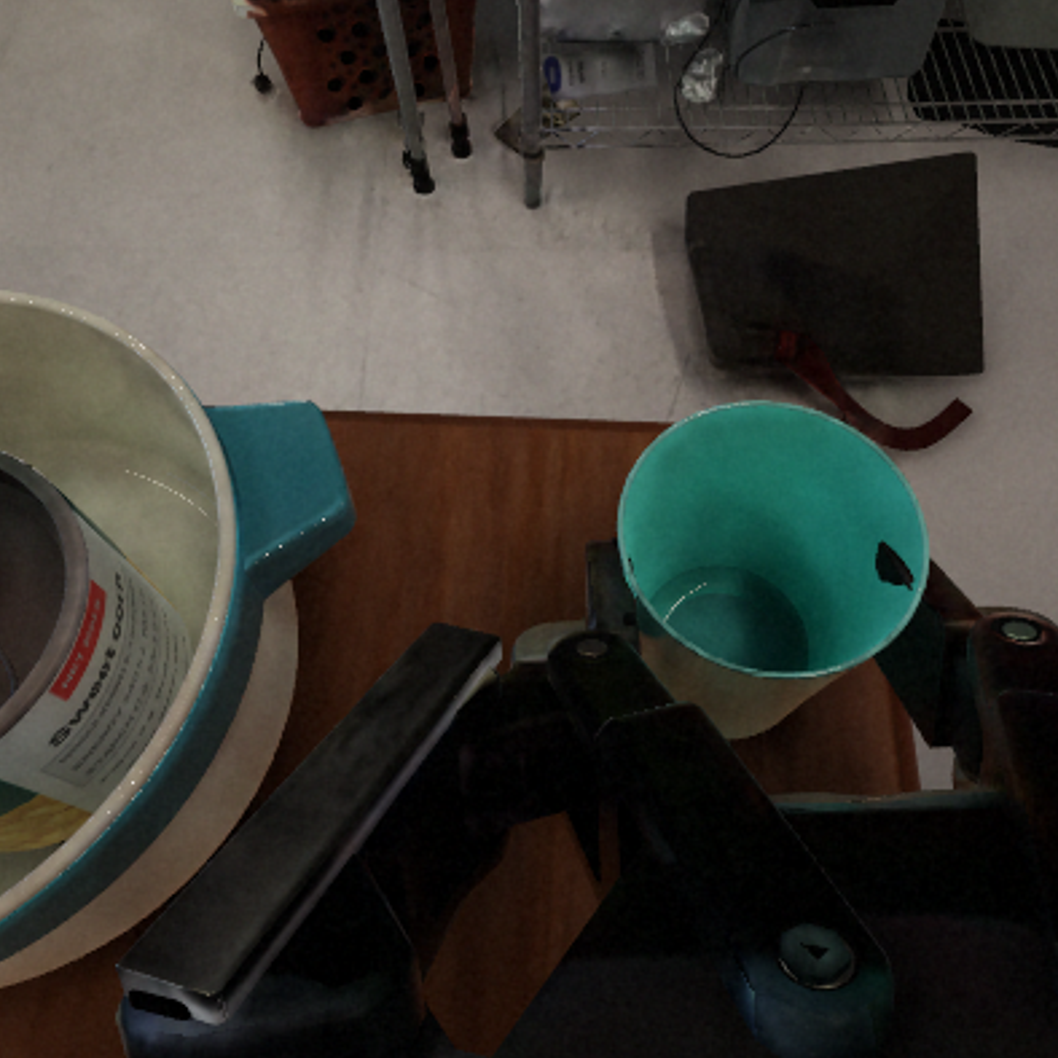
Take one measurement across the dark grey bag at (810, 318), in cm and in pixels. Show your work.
Actual span ≈ 33.9 cm
Edges: (706, 334), (982, 294)
Apparent span = sqrt((982 - 706)^2 + (334 - 294)^2) = 279 px
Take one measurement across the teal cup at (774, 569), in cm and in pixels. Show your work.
Actual span ≈ 4.9 cm
Edges: (673, 424), (846, 671)
Apparent span = sqrt((846 - 673)^2 + (671 - 424)^2) = 302 px
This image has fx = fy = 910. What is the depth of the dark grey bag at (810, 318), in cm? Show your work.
Distance from the camera = focal length * actual span / apparent span = 910 * 33.9 / 279 = 110.6 cm
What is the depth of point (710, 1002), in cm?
7.4
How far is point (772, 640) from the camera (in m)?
0.203
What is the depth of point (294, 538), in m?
0.160
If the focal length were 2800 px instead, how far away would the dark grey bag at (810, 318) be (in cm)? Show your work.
Distance from the camera = focal length * actual span / apparent span = 2800 * 33.9 / 279 = 340.2 cm
